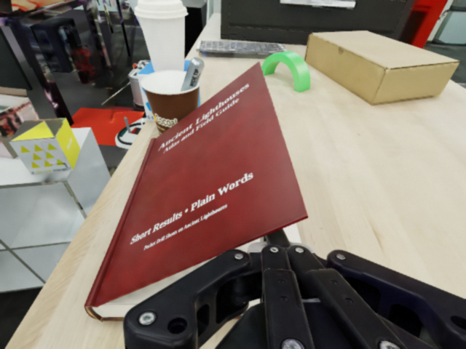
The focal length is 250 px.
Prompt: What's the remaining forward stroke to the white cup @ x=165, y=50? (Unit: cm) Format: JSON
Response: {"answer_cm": 28.6}

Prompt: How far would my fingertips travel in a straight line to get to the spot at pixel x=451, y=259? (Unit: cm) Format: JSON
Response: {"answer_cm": 26.7}

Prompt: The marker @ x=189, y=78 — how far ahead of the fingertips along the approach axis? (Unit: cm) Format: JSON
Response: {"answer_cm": 23.0}

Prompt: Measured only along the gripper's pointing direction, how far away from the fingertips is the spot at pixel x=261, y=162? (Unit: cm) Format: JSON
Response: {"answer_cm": 2.0}

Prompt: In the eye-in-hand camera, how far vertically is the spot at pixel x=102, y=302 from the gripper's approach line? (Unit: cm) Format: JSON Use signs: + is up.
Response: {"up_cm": -6.6}

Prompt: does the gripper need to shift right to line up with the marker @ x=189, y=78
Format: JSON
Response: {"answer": false}

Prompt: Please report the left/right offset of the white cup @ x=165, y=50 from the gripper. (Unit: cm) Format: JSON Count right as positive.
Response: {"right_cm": -12.4}

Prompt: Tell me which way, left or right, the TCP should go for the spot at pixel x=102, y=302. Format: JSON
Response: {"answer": "left"}

